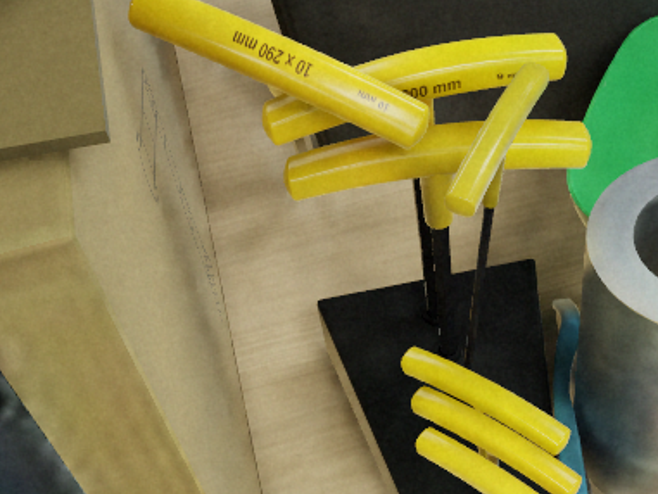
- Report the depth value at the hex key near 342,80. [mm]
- Approx. 413 mm.
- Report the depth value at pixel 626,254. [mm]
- Approx. 425 mm.
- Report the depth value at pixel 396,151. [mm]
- Approx. 434 mm.
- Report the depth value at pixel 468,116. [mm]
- Approx. 673 mm.
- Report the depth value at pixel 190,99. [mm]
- Approx. 786 mm.
